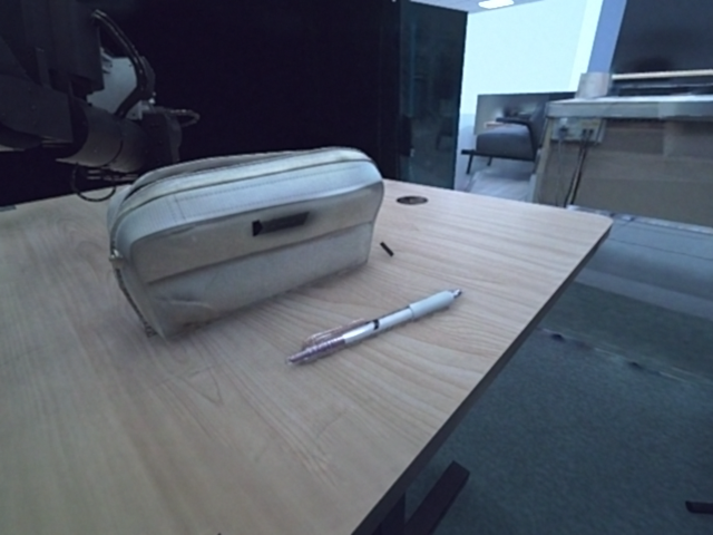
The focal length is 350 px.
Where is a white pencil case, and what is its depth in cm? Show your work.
Location: (292, 225)
Edge pixels: (113, 274), (378, 171)
Apparent size = √((378 − 113)² + (274 − 171)²) = 284 px
Actual size ≈ 19.5 cm
Distance = focal length × actual size / apparent size = 350 × 19.5 / 284 = 24.0 cm
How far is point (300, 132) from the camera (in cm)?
185.0
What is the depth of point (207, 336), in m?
0.253
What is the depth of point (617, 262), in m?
1.643
